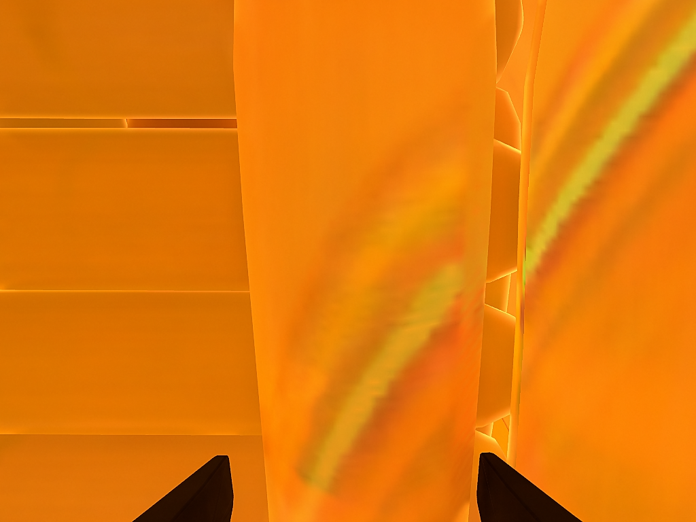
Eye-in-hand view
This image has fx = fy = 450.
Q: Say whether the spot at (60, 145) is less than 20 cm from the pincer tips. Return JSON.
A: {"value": true}
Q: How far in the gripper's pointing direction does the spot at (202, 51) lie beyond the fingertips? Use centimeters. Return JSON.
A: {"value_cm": 3.5}
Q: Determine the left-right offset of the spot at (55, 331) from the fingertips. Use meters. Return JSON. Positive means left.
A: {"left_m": 0.094}
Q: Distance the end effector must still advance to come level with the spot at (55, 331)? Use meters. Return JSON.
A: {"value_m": 0.041}
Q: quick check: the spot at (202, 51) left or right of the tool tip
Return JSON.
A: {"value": "left"}
